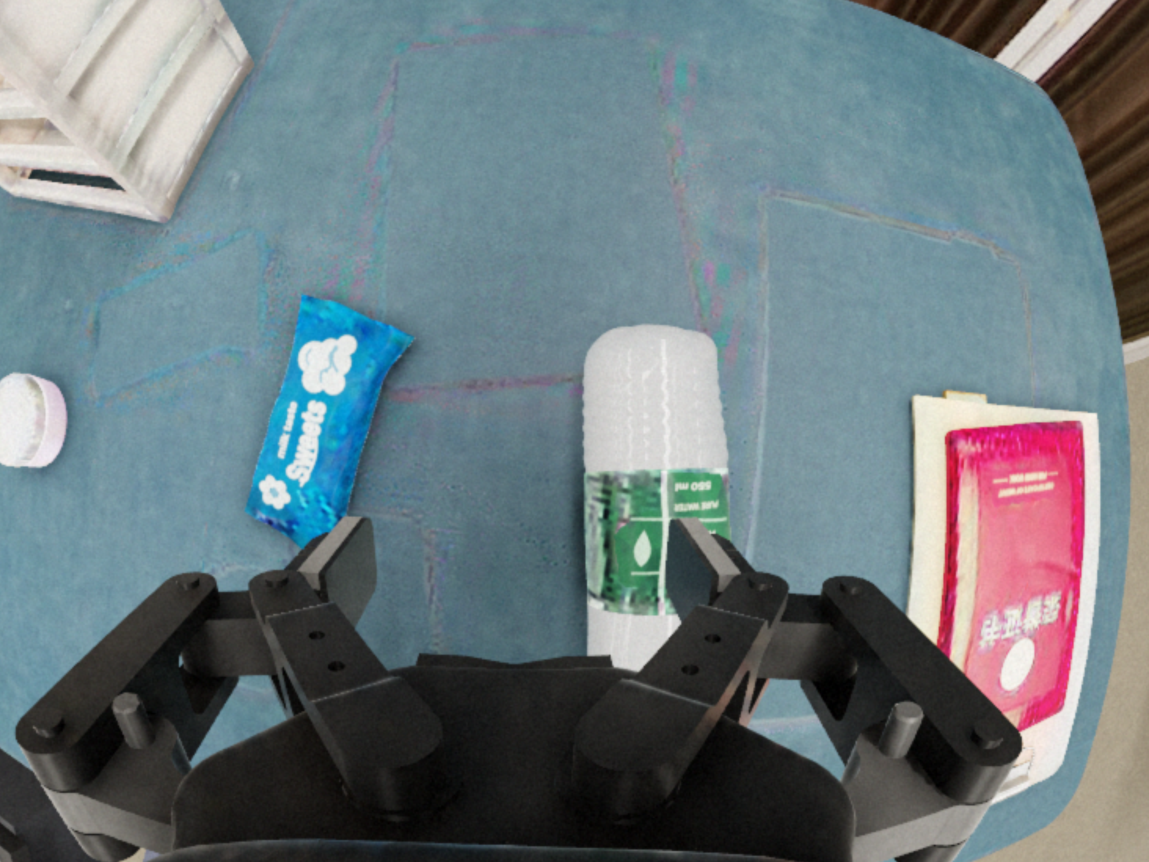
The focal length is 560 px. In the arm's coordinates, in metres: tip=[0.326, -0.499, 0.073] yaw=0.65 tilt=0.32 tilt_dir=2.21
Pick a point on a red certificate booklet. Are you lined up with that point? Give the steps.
Red certificate booklet: at (1002, 586)
Spot straight below the gripper: (522, 520)
Gap right in the image: about 0.304 m
Gap up in the image: about -0.068 m
Image right, in the arm's axes = (cos(yaw), sin(yaw)) = (cos(0.65), sin(0.65)) = (0.796, 0.605)
Image up, in the arm's axes = (-sin(yaw), cos(yaw)) = (-0.605, 0.796)
Move = gap right * image right + gap up * image up = 0.304 * (0.796, 0.605) + (-0.068) * (-0.605, 0.796) = (0.283, 0.130) m
Goal = tip + move = (0.326, -0.499) + (0.283, 0.130) = (0.609, -0.369) m
Length of the move = sqrt(0.283^2 + 0.130^2) = 0.311 m
Lined up (within 0.02 m)? 0.311 >= 0.02, so no
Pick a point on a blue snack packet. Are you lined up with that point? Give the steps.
Blue snack packet: at (330, 415)
Spot straight below the gripper: (522, 520)
Gap right in the image: about -0.093 m
Gap up in the image: about 0.049 m
Image right, in the arm's axes = (cos(yaw), sin(yaw)) = (cos(0.65), sin(0.65)) = (0.796, 0.605)
Image up, in the arm's axes = (-sin(yaw), cos(yaw)) = (-0.605, 0.796)
Move = gap right * image right + gap up * image up = -0.093 * (0.796, 0.605) + 0.049 * (-0.605, 0.796) = (-0.104, -0.017) m
Goal = tip + move = (0.326, -0.499) + (-0.104, -0.017) = (0.222, -0.516) m
Length of the move = sqrt((-0.104)^2 + (-0.017)^2) = 0.105 m
Lined up (within 0.02 m)? 0.105 >= 0.02, so no
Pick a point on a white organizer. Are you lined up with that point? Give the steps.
White organizer: at (3, 46)
Spot straight below the gripper: (522, 520)
Gap right in the image: about -0.228 m
Gap up in the image: about 0.186 m
Image right, in the arm's axes = (cos(yaw), sin(yaw)) = (cos(0.65), sin(0.65)) = (0.796, 0.605)
Image up, in the arm's axes = (-sin(yaw), cos(yaw)) = (-0.605, 0.796)
Move = gap right * image right + gap up * image up = -0.228 * (0.796, 0.605) + 0.186 * (-0.605, 0.796) = (-0.294, 0.010) m
Goal = tip + move = (0.326, -0.499) + (-0.294, 0.010) = (0.032, -0.489) m
Length of the move = sqrt((-0.294)^2 + 0.010^2) = 0.294 m
Lined up (within 0.02 m)? 0.294 >= 0.02, so no
